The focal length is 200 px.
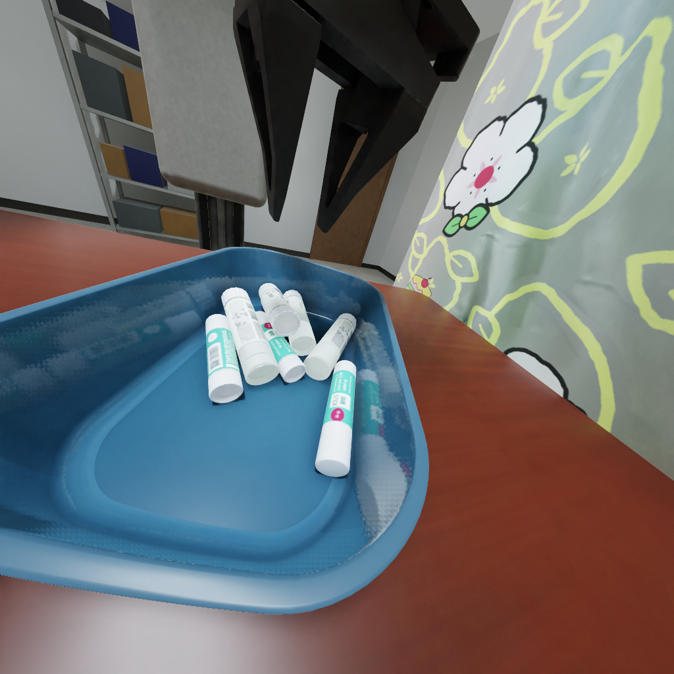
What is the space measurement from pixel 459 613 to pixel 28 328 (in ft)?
0.686

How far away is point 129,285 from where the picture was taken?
11.1cm

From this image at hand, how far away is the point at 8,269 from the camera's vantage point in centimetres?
18.2

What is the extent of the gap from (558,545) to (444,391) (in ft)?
0.369

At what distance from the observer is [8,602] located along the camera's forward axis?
0.063 metres

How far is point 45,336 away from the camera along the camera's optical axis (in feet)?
0.267

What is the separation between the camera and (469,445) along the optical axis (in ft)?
0.526

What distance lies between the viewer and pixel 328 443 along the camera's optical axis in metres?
0.109

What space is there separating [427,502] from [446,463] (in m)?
0.035

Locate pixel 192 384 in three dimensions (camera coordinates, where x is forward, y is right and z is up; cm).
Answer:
(13.5, -9.7, -3.2)

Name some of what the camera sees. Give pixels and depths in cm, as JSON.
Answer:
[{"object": "white glue stick", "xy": [242, 308], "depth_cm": 17.0}]

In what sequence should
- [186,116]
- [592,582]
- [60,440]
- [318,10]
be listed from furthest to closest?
1. [186,116]
2. [592,582]
3. [60,440]
4. [318,10]

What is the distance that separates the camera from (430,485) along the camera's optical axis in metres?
0.127

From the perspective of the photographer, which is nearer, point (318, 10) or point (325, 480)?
point (318, 10)

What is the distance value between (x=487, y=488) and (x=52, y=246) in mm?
484

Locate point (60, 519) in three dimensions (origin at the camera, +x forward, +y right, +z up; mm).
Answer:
(69, -94, -62)

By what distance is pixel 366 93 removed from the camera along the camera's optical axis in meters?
0.107

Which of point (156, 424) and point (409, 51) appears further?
point (156, 424)
